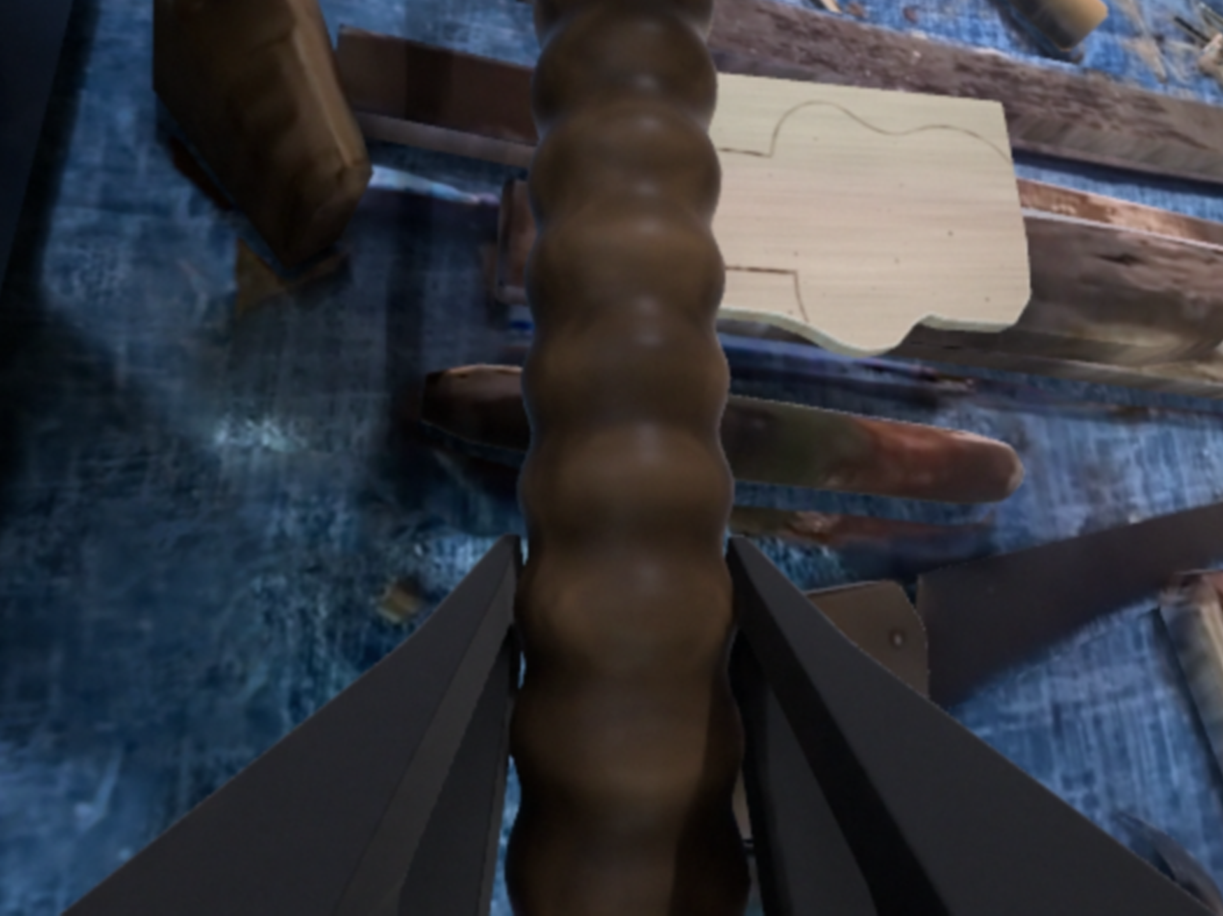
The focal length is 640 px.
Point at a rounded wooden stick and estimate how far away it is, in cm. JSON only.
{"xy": [910, 456], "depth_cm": 32.1}
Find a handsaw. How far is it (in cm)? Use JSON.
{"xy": [1105, 587], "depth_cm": 37.1}
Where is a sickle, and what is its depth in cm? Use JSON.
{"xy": [619, 838], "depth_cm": 8.1}
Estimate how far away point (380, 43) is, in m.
0.329
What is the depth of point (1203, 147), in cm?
46.2
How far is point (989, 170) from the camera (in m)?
0.342
